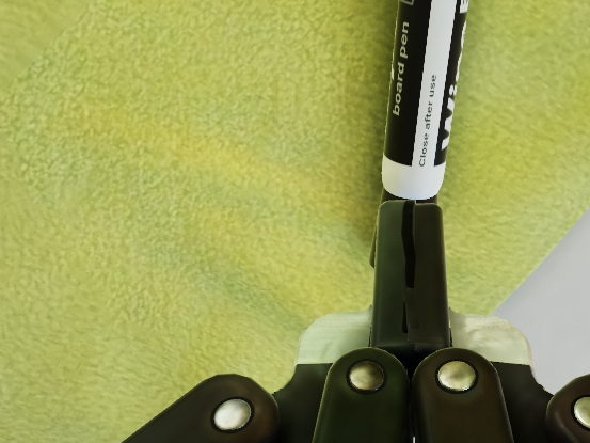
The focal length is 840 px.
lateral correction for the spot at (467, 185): Right.
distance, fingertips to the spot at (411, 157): 63 millimetres.
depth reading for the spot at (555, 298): 266 millimetres.
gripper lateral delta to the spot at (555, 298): Right 46 millimetres.
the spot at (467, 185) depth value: 243 millimetres.
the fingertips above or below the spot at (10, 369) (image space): Above.
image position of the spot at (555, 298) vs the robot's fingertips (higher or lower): Lower.
